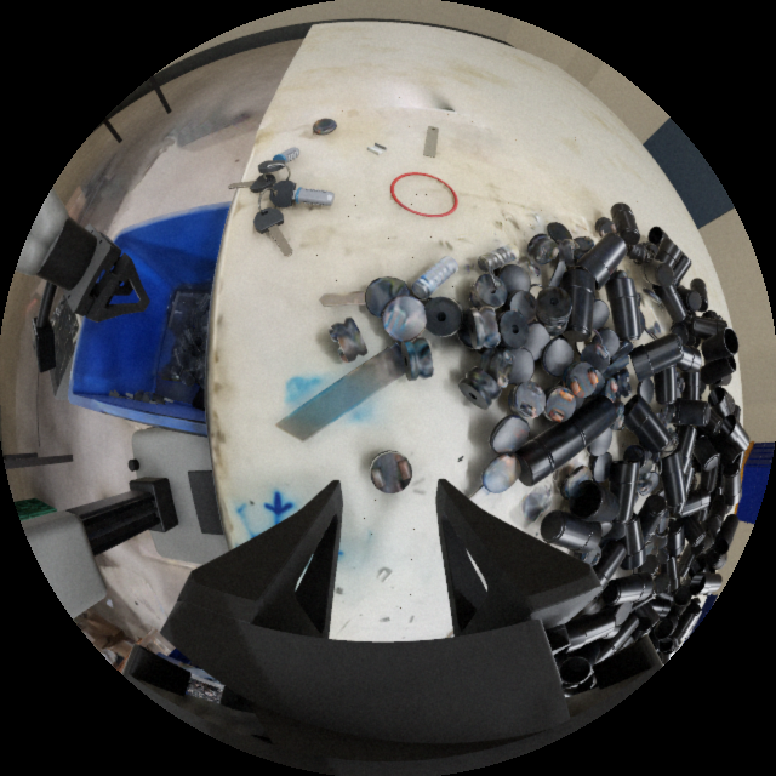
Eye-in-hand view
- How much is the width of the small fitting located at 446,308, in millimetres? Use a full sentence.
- For the small fitting located at 446,308, the width is 19 mm.
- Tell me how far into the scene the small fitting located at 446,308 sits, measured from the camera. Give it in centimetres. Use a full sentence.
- The small fitting located at 446,308 is at a depth of 13 cm.
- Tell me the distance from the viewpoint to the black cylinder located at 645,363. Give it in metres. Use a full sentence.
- Along the camera's viewing axis, the black cylinder located at 645,363 is 0.13 m out.
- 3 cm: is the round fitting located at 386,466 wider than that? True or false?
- False
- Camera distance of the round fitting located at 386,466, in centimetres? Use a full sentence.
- Relative to the camera, the round fitting located at 386,466 sits at a depth of 12 cm.
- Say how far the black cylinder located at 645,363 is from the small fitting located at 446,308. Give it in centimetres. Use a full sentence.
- A string stretched from the black cylinder located at 645,363 to the small fitting located at 446,308 would measure 15 cm.
